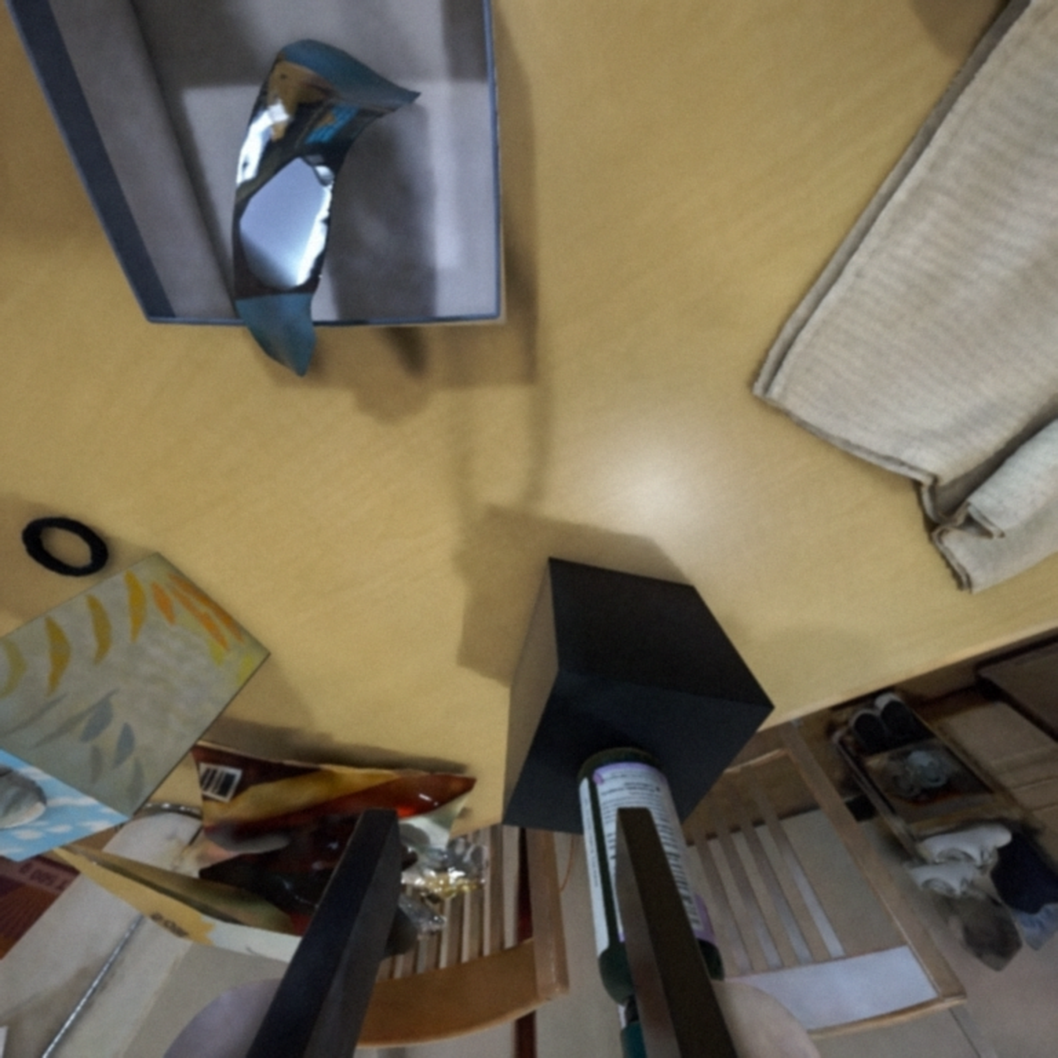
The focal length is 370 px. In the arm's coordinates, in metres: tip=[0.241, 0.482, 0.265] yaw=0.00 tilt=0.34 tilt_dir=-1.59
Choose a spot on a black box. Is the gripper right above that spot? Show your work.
Black box: at (605, 657)
Spot straight below the gripper: (523, 502)
Error right in the picture ≈ 0.045 m
Error up in the picture ≈ -0.050 m
Picture right, in the arm's axes = (cos(yaw), sin(yaw)) = (cos(0.00), sin(0.00)) = (1.000, 0.000)
Picture up, in the arm's axes = (-sin(yaw), cos(yaw)) = (0.000, 1.000)
Move = error right × picture right + error up × picture up = 0.045 × (1.000, 0.000) + (-0.050) × (0.000, 1.000) = (0.045, -0.050) m
New position = tip + move = (0.241, 0.482) + (0.045, -0.050) = (0.286, 0.432) m
Length of the move = √(0.045² + (-0.050)²) = 0.067 m
Lined up (within 0.02 m)? 0.067 ≥ 0.02, so no
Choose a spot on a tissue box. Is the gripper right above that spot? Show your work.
Tissue box: at (101, 704)
Spot straight below the gripper: (523, 502)
Error right in the picture ≈ -0.255 m
Error up in the picture ≈ -0.093 m
Picture right, in the arm's axes = (cos(yaw), sin(yaw)) = (cos(0.00), sin(0.00)) = (1.000, 0.000)
Picture up, in the arm's axes = (-sin(yaw), cos(yaw)) = (0.000, 1.000)
Move = error right × picture right + error up × picture up = -0.255 × (1.000, 0.000) + (-0.093) × (0.000, 1.000) = (-0.255, -0.093) m
New position = tip + move = (0.241, 0.482) + (-0.255, -0.093) = (-0.014, 0.389) m
Length of the move = √((-0.255)² + (-0.093)²) = 0.271 m
Lined up (within 0.02 m)? 0.271 ≥ 0.02, so no
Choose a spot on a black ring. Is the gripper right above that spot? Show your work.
Black ring: at (94, 544)
Spot straight below the gripper: (523, 502)
Error right in the picture ≈ -0.315 m
Error up in the picture ≈ -0.030 m
Picture right, in the arm's axes = (cos(yaw), sin(yaw)) = (cos(0.00), sin(0.00)) = (1.000, 0.000)
Picture up, in the arm's axes = (-sin(yaw), cos(yaw)) = (0.000, 1.000)
Move = error right × picture right + error up × picture up = -0.315 × (1.000, 0.000) + (-0.030) × (0.000, 1.000) = (-0.315, -0.030) m
New position = tip + move = (0.241, 0.482) + (-0.315, -0.030) = (-0.074, 0.452) m
Length of the move = √((-0.315)² + (-0.030)²) = 0.316 m
Lined up (within 0.02 m)? 0.316 ≥ 0.02, so no
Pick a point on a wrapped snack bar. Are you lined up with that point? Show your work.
Wrapped snack bar: at (306, 73)
Spot straight below the gripper: (523, 502)
Error right in the picture ≈ -0.083 m
Error up in the picture ≈ 0.196 m
Picture right, in the arm's axes = (cos(yaw), sin(yaw)) = (cos(0.00), sin(0.00)) = (1.000, 0.000)
Picture up, in the arm's axes = (-sin(yaw), cos(yaw)) = (0.000, 1.000)
Move = error right × picture right + error up × picture up = -0.083 × (1.000, 0.000) + 0.196 × (0.000, 1.000) = (-0.083, 0.196) m
New position = tip + move = (0.241, 0.482) + (-0.083, 0.196) = (0.158, 0.678) m
Length of the move = √((-0.083)² + 0.196²) = 0.213 m
Lined up (within 0.02 m)? 0.213 ≥ 0.02, so no
